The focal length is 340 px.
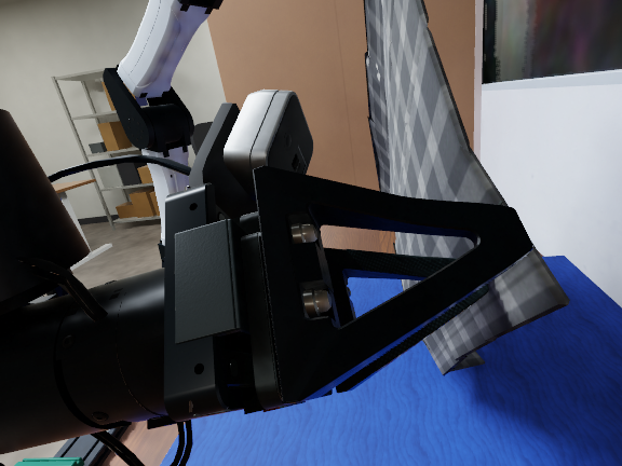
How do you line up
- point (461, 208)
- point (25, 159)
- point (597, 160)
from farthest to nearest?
point (597, 160), point (25, 159), point (461, 208)

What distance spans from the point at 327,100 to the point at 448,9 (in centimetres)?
43.1

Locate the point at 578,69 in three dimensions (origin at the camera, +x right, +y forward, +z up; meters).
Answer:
(0.537, 0.645, 0.328)

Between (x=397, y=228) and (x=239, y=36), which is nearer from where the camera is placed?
(x=397, y=228)

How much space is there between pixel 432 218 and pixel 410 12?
0.144 m

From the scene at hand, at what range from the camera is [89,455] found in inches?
17.69

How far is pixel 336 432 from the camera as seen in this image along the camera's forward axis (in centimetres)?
31.2

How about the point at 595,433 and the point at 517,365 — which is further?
the point at 517,365

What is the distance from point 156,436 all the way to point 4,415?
0.433 meters

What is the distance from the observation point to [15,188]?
119 mm

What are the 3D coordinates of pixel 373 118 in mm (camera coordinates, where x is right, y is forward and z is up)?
(88, 462, 159)

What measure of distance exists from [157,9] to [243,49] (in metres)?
0.680

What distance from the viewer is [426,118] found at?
0.180 meters

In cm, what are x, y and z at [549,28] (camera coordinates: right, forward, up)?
(54.0, 73.1, 46.2)

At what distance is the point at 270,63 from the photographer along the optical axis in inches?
42.53

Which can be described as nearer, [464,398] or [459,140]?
[459,140]

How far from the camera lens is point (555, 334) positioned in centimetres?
37.2

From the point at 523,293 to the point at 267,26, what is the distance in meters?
1.150

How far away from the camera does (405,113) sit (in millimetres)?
229

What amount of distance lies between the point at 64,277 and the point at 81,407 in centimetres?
4.4

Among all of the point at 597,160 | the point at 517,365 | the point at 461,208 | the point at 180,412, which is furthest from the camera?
the point at 597,160

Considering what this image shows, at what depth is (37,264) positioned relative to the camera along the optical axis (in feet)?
0.386

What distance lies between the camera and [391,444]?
0.291 meters
